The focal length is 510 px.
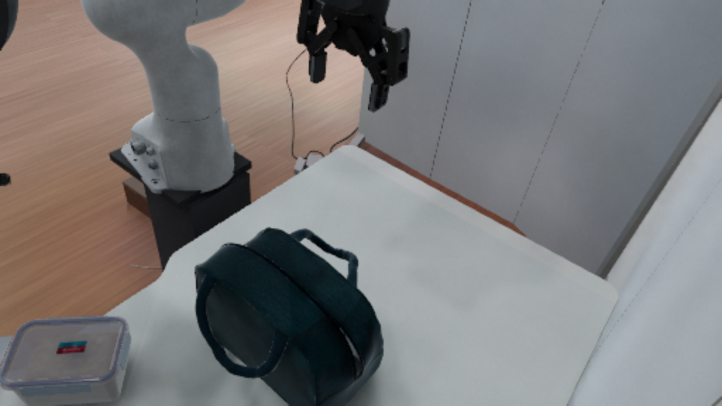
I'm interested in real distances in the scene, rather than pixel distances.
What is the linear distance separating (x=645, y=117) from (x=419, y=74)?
32.44 inches

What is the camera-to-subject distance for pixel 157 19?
69.2cm

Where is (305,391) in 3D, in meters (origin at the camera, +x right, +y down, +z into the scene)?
(-0.063, 0.211, 0.575)

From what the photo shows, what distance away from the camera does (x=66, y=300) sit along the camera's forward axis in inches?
60.77

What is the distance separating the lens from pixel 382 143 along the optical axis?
7.479 ft

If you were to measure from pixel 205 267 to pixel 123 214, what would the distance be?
1.429 metres

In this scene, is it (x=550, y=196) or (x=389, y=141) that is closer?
(x=550, y=196)

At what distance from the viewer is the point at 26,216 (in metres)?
1.781

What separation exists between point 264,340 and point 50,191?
1685 millimetres

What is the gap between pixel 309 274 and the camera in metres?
0.585

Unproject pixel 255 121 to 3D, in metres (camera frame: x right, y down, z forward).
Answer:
(-0.486, -0.375, 2.374)

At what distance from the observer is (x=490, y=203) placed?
2.056 meters

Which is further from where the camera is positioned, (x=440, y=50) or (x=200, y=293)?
(x=440, y=50)

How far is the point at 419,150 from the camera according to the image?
2.155 metres

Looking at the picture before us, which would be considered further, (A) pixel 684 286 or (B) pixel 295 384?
(B) pixel 295 384

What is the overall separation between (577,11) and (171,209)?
4.155 ft

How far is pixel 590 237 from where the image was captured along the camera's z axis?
5.598 feet
